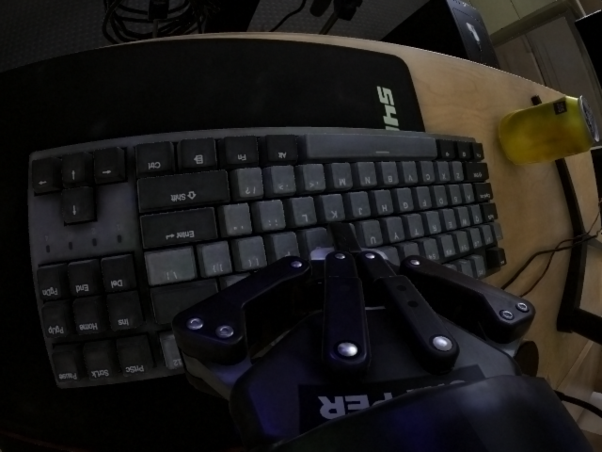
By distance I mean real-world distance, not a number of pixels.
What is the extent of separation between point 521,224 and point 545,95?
30.1 centimetres

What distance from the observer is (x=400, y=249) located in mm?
197

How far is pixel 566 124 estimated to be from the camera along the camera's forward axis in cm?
22.4

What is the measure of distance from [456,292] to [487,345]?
0.099 feet

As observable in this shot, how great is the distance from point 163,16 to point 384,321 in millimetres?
373

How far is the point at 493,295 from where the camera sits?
0.318 feet

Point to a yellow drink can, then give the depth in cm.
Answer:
(562, 126), 23.0 cm

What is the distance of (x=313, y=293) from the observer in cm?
12.0

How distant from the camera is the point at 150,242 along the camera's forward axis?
0.461 feet

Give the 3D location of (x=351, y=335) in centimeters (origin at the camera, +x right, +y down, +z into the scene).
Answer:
(1.3, 2.8, 7.5)

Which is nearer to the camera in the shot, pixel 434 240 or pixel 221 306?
pixel 221 306

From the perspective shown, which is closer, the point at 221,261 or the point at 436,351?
the point at 436,351

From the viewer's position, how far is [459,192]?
22.8 centimetres

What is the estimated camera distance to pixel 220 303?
94 mm

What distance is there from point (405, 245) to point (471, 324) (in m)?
0.091

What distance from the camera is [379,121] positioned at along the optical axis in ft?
0.776

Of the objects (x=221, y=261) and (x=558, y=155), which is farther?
(x=558, y=155)

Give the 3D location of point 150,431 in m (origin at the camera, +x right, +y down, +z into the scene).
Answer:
(-0.099, 0.136, 0.157)
